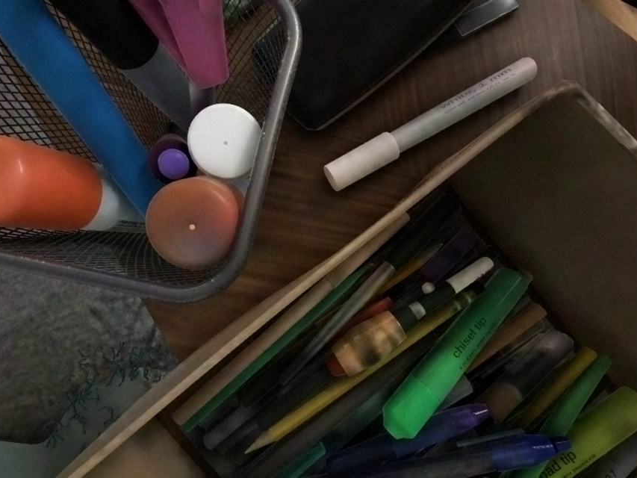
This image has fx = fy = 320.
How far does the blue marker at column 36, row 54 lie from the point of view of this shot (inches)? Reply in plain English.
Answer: That's 3.5 inches.
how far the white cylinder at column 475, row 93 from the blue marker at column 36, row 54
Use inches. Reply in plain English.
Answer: It comes to 8.2 inches.
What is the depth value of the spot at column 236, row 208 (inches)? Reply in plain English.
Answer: It's roughly 3.6 inches from the lens.
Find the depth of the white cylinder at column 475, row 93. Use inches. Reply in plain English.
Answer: About 7.8 inches.
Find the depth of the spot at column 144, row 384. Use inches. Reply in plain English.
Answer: The depth is 22.5 inches.
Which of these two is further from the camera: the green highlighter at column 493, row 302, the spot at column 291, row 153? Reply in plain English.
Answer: The farther one is the spot at column 291, row 153.
